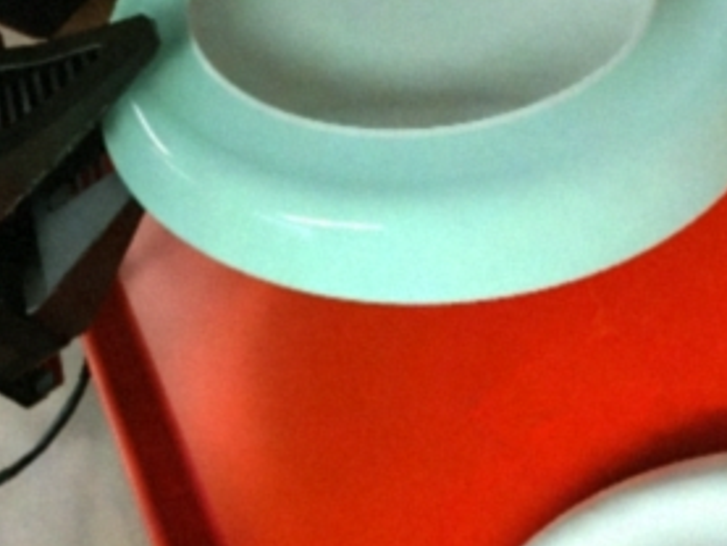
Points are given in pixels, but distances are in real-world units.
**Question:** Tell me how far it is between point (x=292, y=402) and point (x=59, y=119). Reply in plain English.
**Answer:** A straight line from point (x=292, y=402) to point (x=59, y=119) would be 12.9 centimetres long.

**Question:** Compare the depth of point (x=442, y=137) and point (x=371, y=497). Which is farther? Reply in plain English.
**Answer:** Comparing point (x=442, y=137) with point (x=371, y=497), the object at greater depth is point (x=371, y=497).

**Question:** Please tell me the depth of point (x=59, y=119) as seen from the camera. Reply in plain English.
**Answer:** Relative to the camera, point (x=59, y=119) sits at a depth of 22.0 centimetres.

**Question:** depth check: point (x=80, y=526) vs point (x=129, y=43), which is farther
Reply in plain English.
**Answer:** Between point (x=129, y=43) and point (x=80, y=526), the one that lies farther from the camera is point (x=80, y=526).

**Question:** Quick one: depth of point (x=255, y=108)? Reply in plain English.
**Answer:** The z-distance from the camera to point (x=255, y=108) is 22.8 centimetres.

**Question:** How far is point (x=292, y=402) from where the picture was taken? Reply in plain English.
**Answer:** From where the picture was taken, point (x=292, y=402) is about 30.8 centimetres away.

